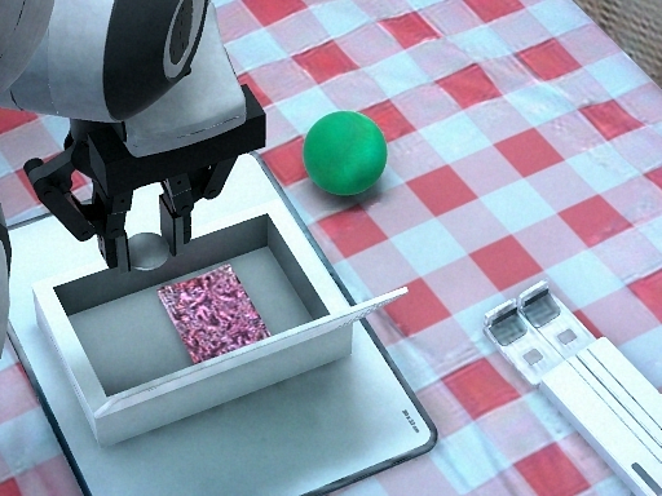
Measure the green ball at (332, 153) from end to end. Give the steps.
Real span ≈ 6.2 cm
Edges: (302, 153), (387, 153)
Span in pixels = 387 - 302 = 85 px
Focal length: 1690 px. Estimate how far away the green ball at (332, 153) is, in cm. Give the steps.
Distance = focal length · real span / span in pixels = 1690 · 6.2 / 85 = 123.3 cm
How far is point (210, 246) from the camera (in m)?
1.19
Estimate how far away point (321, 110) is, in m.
1.32
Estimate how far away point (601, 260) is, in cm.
123.0
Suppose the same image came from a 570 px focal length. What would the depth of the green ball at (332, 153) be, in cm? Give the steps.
Distance = focal length · real span / span in pixels = 570 · 6.2 / 85 = 41.6 cm
